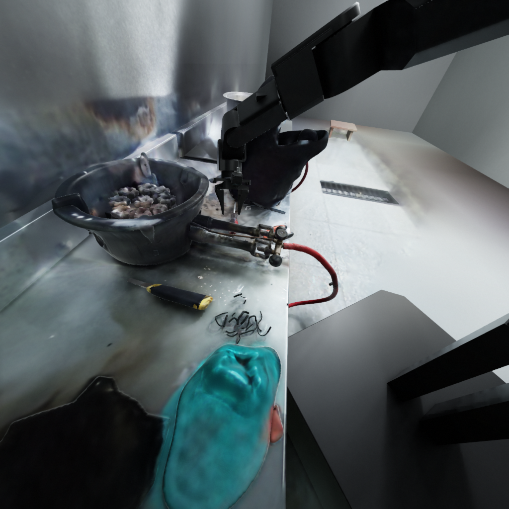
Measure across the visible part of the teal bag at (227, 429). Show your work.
Physical span ≈ 14.6 cm
Opposite edges: (175, 418), (269, 438)
Span in pixels = sqrt((269 - 175)^2 + (438 - 418)^2) = 96 px
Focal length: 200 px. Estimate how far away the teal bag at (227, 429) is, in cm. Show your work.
Depth = focal length * physical span / span in pixels = 200 * 14.6 / 96 = 30.4 cm
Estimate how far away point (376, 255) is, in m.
1.355
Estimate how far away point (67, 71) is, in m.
0.491
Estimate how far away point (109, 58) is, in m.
0.597
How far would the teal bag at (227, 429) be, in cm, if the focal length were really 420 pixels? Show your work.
Depth = focal length * physical span / span in pixels = 420 * 14.6 / 96 = 63.9 cm
